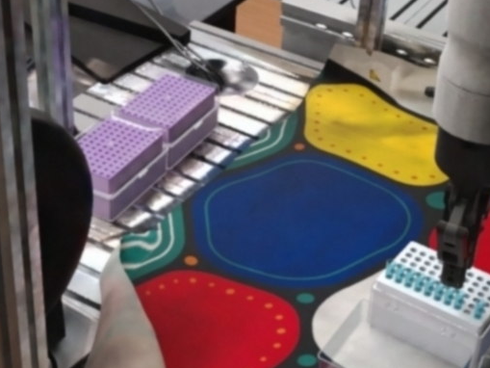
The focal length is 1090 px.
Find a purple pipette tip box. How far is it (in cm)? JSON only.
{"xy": [168, 94], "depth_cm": 133.0}
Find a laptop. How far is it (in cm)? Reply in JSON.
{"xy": [121, 54], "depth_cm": 150.2}
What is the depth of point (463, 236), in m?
0.924
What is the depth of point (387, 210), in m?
1.260
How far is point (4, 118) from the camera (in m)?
0.700
